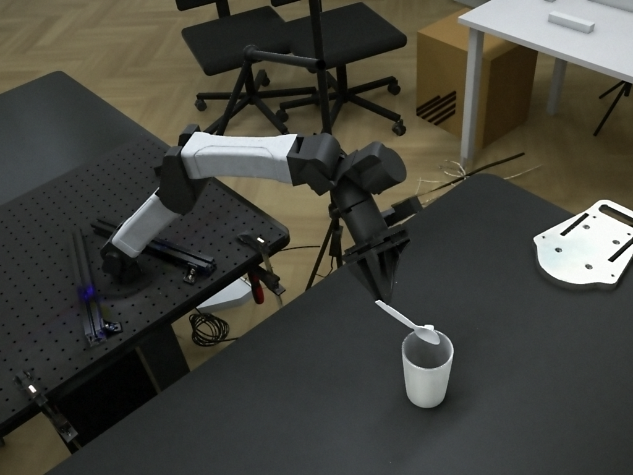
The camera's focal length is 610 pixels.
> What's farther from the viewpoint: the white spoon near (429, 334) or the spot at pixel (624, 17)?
My answer is the spot at pixel (624, 17).
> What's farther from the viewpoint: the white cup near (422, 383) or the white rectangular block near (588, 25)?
My answer is the white rectangular block.
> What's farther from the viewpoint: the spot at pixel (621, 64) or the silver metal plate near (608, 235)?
My answer is the spot at pixel (621, 64).
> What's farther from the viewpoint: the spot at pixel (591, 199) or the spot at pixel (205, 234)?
My answer is the spot at pixel (591, 199).
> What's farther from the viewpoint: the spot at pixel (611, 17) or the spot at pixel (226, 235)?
My answer is the spot at pixel (611, 17).
